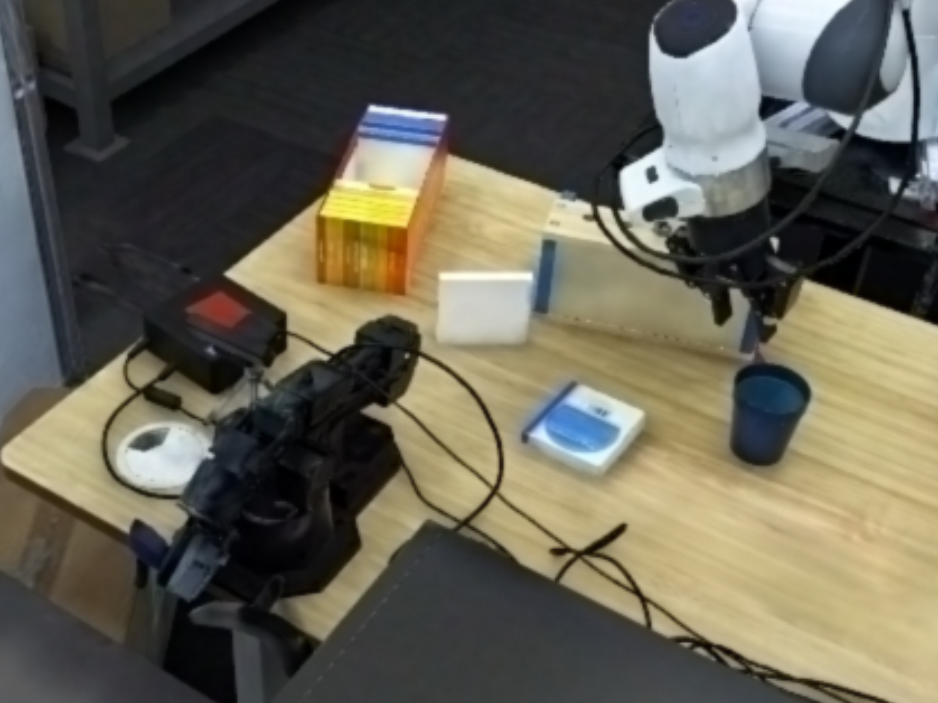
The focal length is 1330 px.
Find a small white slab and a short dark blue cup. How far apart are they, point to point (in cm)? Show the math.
Small white slab: at (466, 314), depth ≈ 145.0 cm
Short dark blue cup: at (780, 397), depth ≈ 134.9 cm
Offset in the image plane ≈ 32.4 cm
Depth offset = 145.0 - 134.9 = 10.1 cm
Straight-line distance = √(offset in the image plane² + depth offset²) = √(32.4² + 10.1²) = 33.9 cm
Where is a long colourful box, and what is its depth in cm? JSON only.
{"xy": [390, 260], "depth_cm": 151.6}
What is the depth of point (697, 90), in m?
1.071
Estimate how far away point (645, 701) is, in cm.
61.8
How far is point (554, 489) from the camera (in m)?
1.304
